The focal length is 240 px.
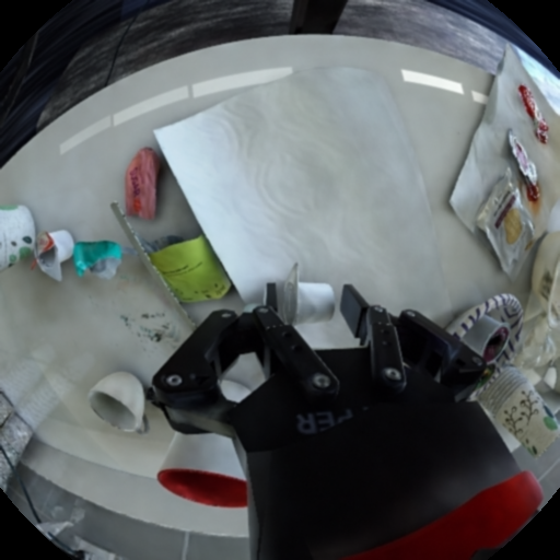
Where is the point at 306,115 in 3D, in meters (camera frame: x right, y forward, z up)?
(0.019, 0.144, 0.118)

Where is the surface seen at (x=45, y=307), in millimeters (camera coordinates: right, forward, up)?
(-280, 187, -33)

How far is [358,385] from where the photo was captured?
2.92 inches

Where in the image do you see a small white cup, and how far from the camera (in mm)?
(124, 399), 173 mm

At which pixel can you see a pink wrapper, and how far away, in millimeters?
(139,196), 151 millimeters

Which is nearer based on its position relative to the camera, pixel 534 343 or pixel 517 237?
pixel 517 237

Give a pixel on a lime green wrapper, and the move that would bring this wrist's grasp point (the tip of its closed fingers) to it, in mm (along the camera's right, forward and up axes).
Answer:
(198, 264), offset (-77, -10, 22)

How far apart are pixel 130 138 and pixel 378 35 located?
4.570ft

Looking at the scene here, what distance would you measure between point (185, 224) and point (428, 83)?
0.242m

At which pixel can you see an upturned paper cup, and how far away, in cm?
(523, 399), 19.1 cm

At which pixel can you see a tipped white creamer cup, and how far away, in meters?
(314, 299), 0.158 meters

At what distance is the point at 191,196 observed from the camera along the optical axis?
143 millimetres

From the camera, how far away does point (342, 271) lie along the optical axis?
0.185 meters

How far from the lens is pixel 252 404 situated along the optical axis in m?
0.069

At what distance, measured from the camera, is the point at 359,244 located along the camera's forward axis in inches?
7.02

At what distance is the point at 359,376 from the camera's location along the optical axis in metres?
0.079

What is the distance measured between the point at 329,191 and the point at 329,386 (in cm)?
13.8

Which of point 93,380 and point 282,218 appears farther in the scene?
point 93,380

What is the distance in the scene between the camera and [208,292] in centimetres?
18.0

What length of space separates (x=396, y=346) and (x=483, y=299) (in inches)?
8.76

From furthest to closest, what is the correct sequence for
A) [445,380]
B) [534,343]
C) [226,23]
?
[226,23] > [534,343] > [445,380]

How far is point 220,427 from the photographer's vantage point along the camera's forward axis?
6.7 centimetres

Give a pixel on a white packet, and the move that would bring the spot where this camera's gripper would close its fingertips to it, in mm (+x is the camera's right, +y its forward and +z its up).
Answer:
(518, 225), offset (237, -8, 69)
